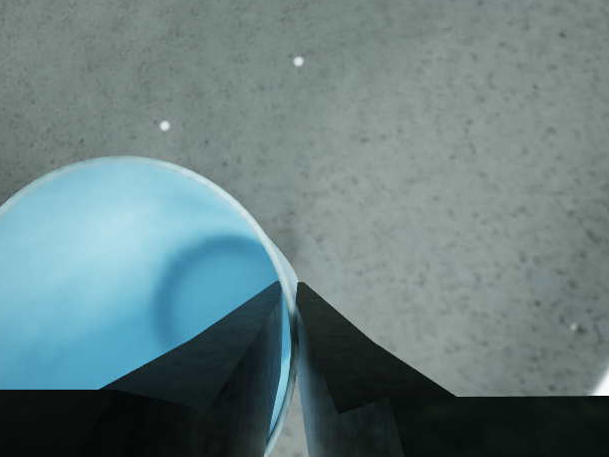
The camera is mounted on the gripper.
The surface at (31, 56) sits 0.24 metres from the camera.
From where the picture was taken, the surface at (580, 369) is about 0.19 metres away.
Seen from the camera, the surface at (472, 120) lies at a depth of 0.20 metres.
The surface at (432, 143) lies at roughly 0.20 metres from the camera.
